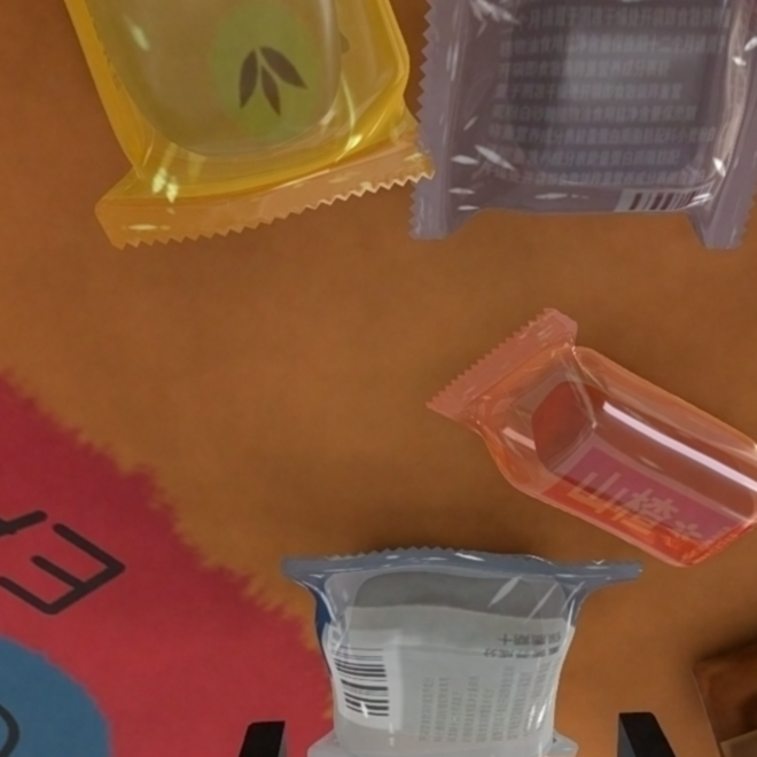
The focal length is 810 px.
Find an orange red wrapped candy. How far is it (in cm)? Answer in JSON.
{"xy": [555, 405], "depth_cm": 14.1}
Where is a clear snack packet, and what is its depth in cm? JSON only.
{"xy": [482, 658], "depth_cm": 16.5}
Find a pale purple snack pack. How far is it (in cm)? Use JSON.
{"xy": [567, 9], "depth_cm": 10.4}
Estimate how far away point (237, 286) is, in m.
0.15
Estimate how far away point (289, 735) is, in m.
0.22
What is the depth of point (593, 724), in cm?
22.7
